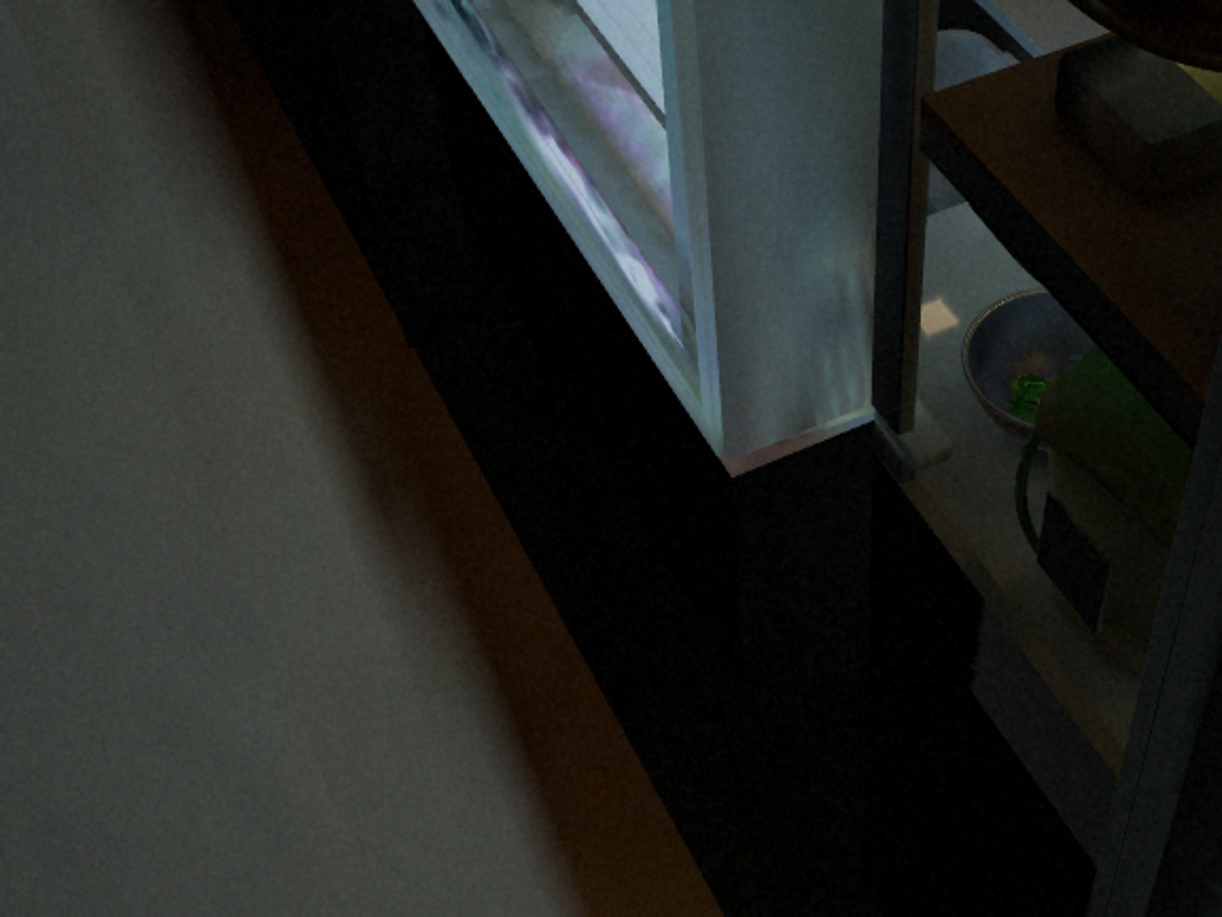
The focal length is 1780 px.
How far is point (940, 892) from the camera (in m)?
2.021
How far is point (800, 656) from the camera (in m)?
1.774
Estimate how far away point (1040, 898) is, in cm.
172.5
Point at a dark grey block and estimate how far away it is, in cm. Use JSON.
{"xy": [1125, 98], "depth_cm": 115.9}
